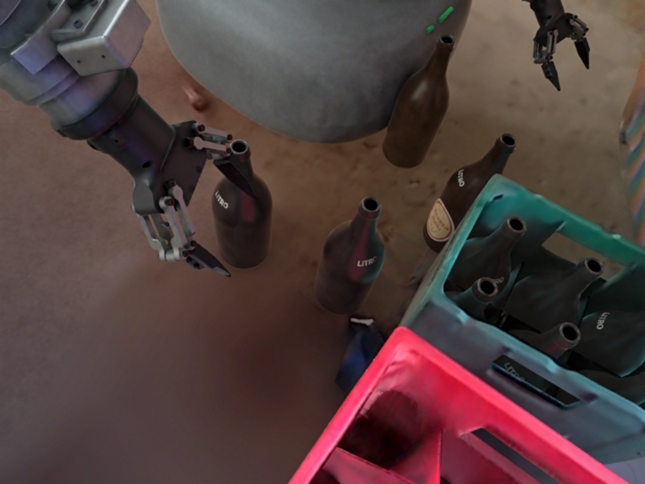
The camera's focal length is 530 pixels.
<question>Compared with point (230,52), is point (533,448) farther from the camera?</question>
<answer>Nope.</answer>
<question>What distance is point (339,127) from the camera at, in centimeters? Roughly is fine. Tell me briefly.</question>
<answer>About 93 centimeters from the camera.</answer>
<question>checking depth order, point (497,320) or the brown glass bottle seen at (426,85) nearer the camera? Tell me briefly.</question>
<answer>Point (497,320), I think.</answer>
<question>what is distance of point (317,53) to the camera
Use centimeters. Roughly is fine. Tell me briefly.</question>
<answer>Roughly 83 centimeters.</answer>
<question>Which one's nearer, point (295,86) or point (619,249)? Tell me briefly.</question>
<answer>Point (619,249) is nearer the lens.</answer>
